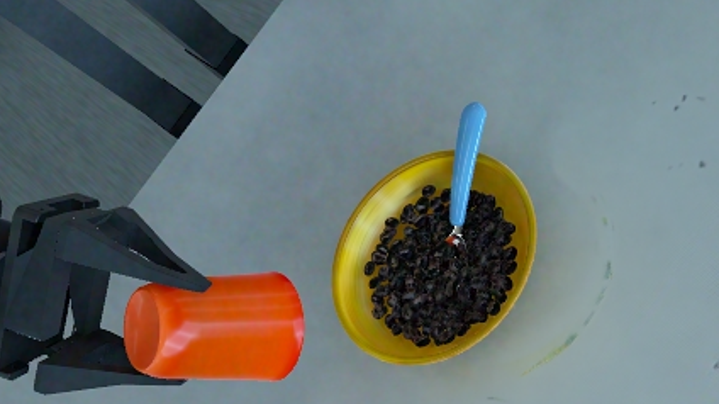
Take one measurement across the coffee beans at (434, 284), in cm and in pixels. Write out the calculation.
Real span ≈ 11.1 cm
Edges: (409, 339), (478, 191)
Span in the image = √((478 - 409)² + (339 - 191)²) = 163 px
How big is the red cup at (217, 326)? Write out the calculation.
Real span ≈ 10.3 cm
Edges: (123, 326), (305, 326)
Span in the image = 305 - 123 = 182 px
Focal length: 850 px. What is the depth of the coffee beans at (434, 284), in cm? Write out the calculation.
Distance = focal length · real span / span in the image = 850 · 11.1 / 163 = 57.9 cm
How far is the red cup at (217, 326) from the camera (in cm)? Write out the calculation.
Distance = focal length · real span / span in the image = 850 · 10.3 / 182 = 48.1 cm
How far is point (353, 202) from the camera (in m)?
0.670
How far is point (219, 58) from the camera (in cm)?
102.1
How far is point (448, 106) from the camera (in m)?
0.661
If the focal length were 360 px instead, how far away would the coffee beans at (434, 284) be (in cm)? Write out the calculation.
Distance = focal length · real span / span in the image = 360 · 11.1 / 163 = 24.5 cm
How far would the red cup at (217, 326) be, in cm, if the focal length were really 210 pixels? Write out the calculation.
Distance = focal length · real span / span in the image = 210 · 10.3 / 182 = 11.9 cm
